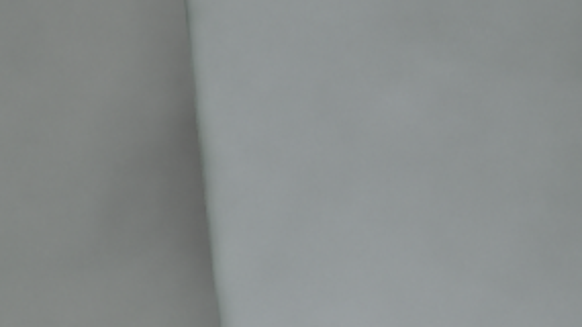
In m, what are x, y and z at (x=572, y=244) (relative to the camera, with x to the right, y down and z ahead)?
(0.131, 0.037, 0.571)

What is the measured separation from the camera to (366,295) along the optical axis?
56.3 cm

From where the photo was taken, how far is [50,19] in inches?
30.76

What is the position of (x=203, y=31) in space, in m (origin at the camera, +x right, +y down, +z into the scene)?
(-0.043, -0.064, 0.588)

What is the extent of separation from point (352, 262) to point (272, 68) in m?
0.101

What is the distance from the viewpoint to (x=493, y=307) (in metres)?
0.563

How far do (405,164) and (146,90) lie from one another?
0.250 meters

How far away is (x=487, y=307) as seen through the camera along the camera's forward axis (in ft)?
1.848

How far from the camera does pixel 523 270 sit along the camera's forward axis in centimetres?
56.7

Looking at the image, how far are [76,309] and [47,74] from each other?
0.497 feet

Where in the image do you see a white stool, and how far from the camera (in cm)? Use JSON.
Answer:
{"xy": [409, 129], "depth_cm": 58.0}

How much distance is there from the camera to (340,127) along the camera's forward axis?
58.0 cm

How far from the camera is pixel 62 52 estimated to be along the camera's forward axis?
30.58 inches

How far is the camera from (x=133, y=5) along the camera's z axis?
78.5 centimetres

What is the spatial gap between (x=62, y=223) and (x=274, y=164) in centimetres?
22.6
